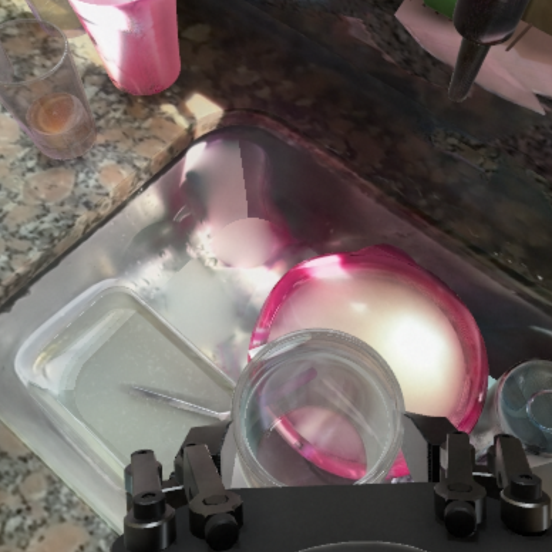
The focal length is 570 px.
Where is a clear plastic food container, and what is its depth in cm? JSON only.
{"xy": [110, 356], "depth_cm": 53.2}
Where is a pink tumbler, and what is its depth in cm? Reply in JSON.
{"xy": [125, 4], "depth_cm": 40.9}
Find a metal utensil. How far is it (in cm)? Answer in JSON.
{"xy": [172, 403], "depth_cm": 51.1}
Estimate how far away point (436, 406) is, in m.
0.468
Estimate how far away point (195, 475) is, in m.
0.132
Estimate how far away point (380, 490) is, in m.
0.137
